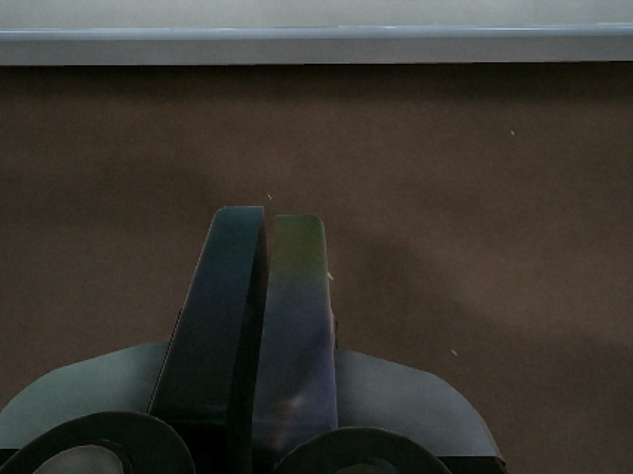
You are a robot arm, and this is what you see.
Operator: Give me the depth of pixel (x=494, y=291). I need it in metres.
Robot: 0.121
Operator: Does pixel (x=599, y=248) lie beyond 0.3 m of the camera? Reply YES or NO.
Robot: NO.
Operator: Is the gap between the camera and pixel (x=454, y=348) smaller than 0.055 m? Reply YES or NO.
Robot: NO.
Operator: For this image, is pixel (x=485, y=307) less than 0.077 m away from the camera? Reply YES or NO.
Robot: NO.
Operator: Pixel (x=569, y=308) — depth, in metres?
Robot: 0.121
